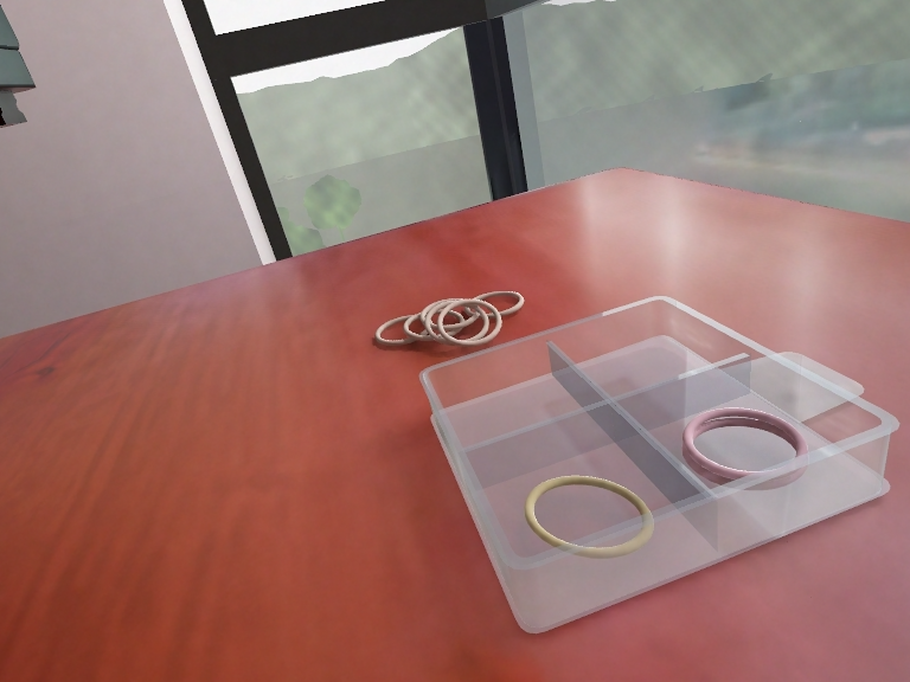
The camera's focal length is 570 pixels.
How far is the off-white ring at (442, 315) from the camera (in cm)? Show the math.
Physical size ~ 2.0 cm
Edges: (437, 323), (501, 323)
Apparent size = 501 - 437 = 64 px
Distance from the camera = focal length * physical size / apparent size = 570 * 2.0 / 64 = 17.8 cm
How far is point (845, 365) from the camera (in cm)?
12.7
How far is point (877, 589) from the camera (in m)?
0.080
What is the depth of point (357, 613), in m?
0.095
